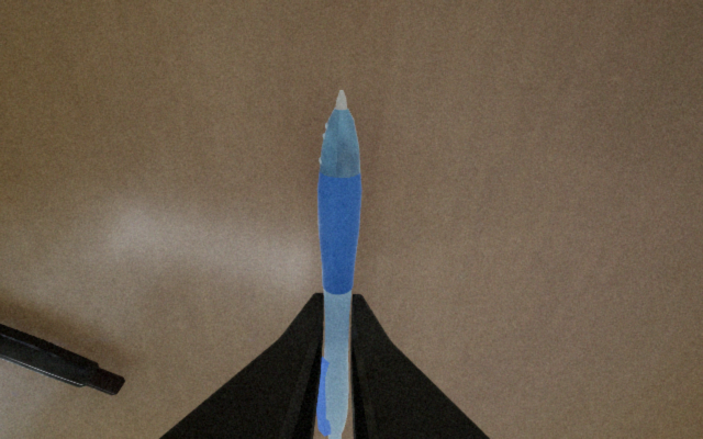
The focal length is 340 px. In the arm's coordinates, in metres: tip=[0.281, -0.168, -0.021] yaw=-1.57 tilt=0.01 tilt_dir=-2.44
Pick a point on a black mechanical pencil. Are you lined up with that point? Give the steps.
Black mechanical pencil: at (25, 355)
Spot straight below the gripper: (339, 272)
Gap right in the picture ~ -0.126 m
Gap up in the picture ~ -0.037 m
Picture right, in the arm's axes = (cos(yaw), sin(yaw)) = (cos(-1.57), sin(-1.57)) = (0.001, -1.000)
Picture up, in the arm's axes = (-sin(yaw), cos(yaw)) = (1.000, 0.001)
Move = gap right * picture right + gap up * picture up = -0.126 * (0.001, -1.000) + (-0.037) * (1.000, 0.001) = (-0.037, 0.126) m
Target = tip + move = (0.281, -0.168) + (-0.037, 0.126) = (0.244, -0.042) m
Length of the move = sqrt((-0.037)**2 + 0.126**2) = 0.131 m
Lined up (within 0.02 m)? 0.131 >= 0.02, so no
